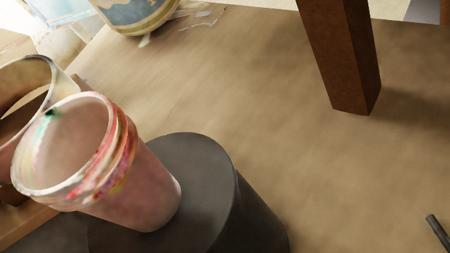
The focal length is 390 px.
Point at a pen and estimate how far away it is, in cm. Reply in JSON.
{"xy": [438, 228], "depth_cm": 24.9}
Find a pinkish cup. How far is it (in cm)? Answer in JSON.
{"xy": [98, 165], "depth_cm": 14.6}
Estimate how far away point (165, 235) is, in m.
0.193
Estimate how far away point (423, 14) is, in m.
0.938
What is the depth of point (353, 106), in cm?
31.5
